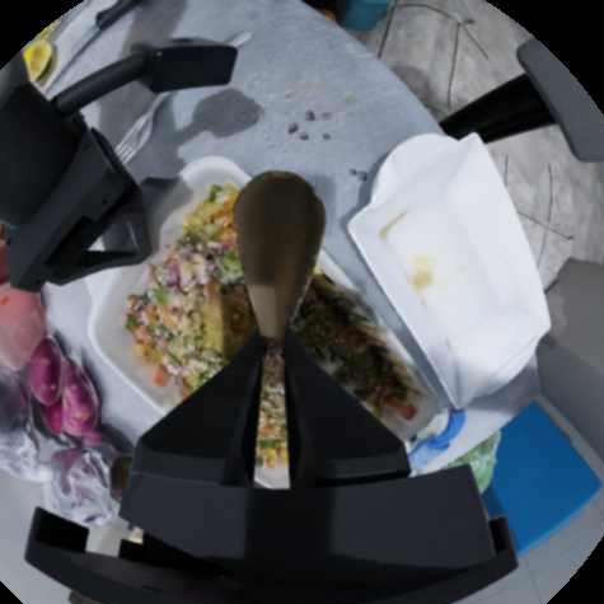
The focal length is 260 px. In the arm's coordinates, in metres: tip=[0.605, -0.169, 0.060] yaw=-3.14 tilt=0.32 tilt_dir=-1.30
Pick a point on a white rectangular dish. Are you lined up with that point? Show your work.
White rectangular dish: at (432, 183)
Going straight down, the gripper lands at: (285, 292)
Offset right in the picture ≈ 0.107 m
Offset up in the picture ≈ 0.093 m
Picture right, in the arm's axes = (cos(yaw), sin(yaw)) = (cos(-3.14), sin(-3.14)) = (-1.000, -0.002)
Picture up, in the arm's axes = (-sin(yaw), cos(yaw)) = (0.002, -1.000)
Move = offset right × picture right + offset up × picture up = 0.107 × (-1.000, -0.002) + 0.093 × (0.002, -1.000) = (-0.107, -0.093) m
New position = tip + move = (0.605, -0.169) + (-0.107, -0.093) = (0.498, -0.262) m
Distance to move = √((-0.107)² + (-0.093)²) = 0.142 m
Lined up (within 0.02 m)? 0.142 ≥ 0.02, so no
